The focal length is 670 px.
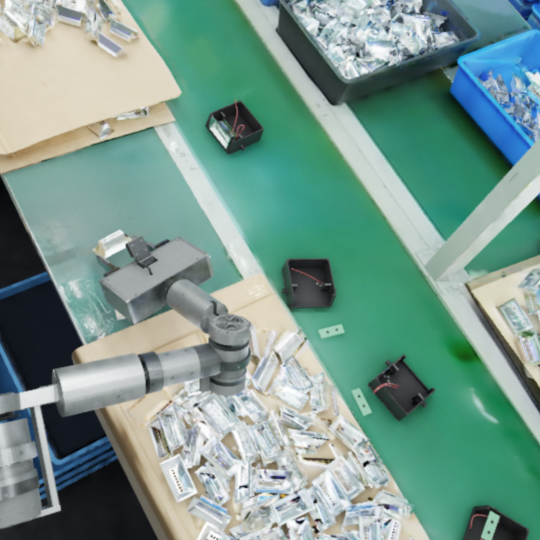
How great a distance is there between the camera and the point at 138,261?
3.392ft

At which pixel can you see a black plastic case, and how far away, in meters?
(394, 387), 1.145 meters

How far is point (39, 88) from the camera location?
1.249 meters

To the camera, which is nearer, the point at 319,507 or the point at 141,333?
the point at 319,507

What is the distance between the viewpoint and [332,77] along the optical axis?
140.8cm

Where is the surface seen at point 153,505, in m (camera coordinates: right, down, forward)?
(-0.174, 0.350, 0.993)

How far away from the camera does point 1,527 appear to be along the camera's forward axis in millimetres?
727

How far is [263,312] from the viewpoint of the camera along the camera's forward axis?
117.6 centimetres

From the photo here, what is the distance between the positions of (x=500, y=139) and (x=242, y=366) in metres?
0.902

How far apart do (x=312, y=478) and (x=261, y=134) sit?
2.204ft

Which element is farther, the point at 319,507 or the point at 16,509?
the point at 319,507

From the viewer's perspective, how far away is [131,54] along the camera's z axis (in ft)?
4.394

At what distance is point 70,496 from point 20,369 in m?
0.404

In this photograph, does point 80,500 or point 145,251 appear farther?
point 80,500

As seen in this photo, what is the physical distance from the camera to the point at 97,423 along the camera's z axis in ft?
4.693

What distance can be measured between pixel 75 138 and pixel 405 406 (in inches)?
30.52

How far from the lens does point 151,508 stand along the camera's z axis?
3.296 feet

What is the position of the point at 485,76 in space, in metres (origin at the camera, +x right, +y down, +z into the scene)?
(0.493, -0.443, 1.546)

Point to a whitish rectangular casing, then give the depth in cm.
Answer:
[259, 413], 108.4 cm
